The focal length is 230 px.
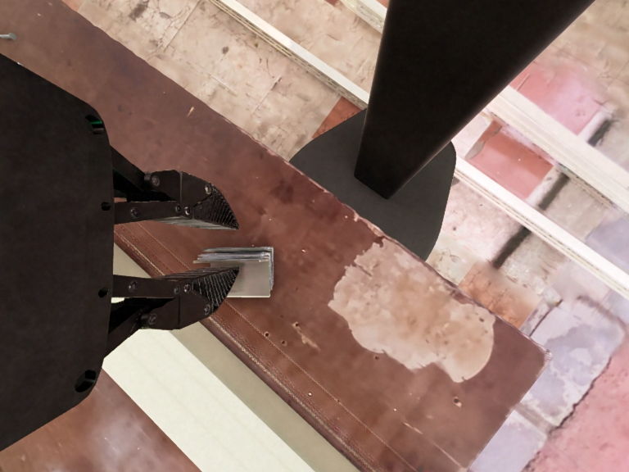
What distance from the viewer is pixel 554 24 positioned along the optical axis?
0.544 feet

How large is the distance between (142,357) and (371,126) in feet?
1.540

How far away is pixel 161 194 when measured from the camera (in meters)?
0.109

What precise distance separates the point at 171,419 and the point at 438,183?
0.821m

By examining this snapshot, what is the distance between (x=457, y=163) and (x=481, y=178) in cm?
10.7

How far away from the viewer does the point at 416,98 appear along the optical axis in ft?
1.006

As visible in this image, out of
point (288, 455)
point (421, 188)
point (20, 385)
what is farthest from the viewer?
point (421, 188)

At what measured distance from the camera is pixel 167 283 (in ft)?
0.353

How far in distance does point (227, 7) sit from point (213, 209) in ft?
4.866

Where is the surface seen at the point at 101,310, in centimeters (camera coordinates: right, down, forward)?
(-6.0, 2.1, 6.4)

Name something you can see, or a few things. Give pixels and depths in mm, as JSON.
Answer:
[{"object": "long white strip", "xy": [545, 228], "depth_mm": 872}]

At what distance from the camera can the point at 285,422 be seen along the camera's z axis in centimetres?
19.5

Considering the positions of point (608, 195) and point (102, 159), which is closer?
point (102, 159)

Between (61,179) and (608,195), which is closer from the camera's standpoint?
(61,179)

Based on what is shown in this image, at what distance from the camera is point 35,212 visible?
0.051 m

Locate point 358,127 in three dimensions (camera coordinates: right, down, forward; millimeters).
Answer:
(149, -368, 777)

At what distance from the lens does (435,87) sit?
27.3 cm

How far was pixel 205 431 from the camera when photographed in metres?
0.185
